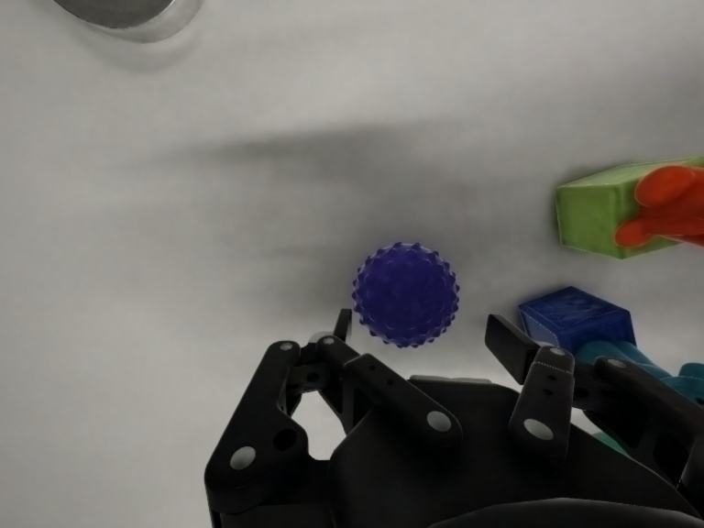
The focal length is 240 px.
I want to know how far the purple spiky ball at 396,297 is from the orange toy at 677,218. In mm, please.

170

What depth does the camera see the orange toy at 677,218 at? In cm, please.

14

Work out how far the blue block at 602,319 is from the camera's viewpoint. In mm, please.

183

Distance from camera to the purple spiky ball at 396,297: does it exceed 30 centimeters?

no

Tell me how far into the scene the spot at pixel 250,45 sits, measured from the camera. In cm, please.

19

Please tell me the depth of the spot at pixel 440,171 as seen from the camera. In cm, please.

21

